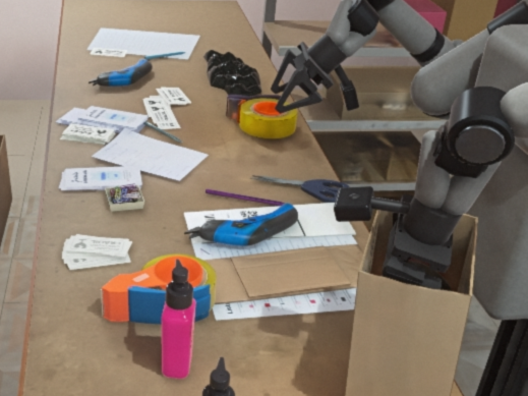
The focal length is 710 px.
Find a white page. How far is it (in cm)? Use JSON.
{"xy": [179, 42], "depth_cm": 214.2}
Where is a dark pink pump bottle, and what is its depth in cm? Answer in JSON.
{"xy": [177, 366], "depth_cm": 93.9}
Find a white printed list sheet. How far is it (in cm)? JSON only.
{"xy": [311, 302], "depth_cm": 110.2}
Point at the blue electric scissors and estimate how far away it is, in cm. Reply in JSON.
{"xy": [128, 77], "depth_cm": 181.1}
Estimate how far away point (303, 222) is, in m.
1.296
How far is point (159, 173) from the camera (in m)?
1.427
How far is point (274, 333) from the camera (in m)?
1.040
